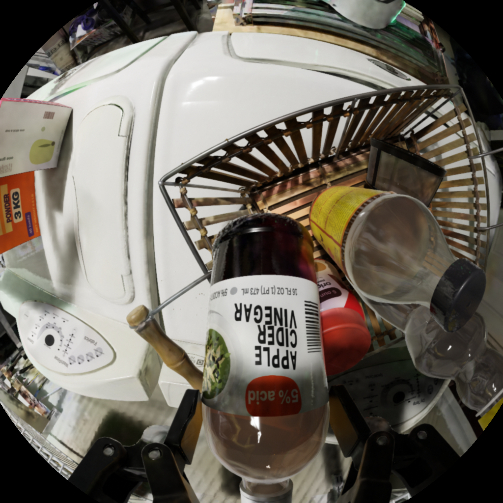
<question>What's the left-right and up-down distance between where the gripper is pointing and the white machine at pixel (291,57)? Give it in cm.</question>
<answer>right 4.5cm and up 32.5cm</answer>
<question>What's the left-right and up-down distance between where the gripper is pointing and the basket at pixel (342,164)? Give it in cm.</question>
<answer>right 9.7cm and up 16.5cm</answer>
<question>What's the left-right and up-down distance between where the gripper is pointing and the white lid panel at pixel (97,228)? Give it in cm.</question>
<answer>left 23.6cm and up 9.4cm</answer>
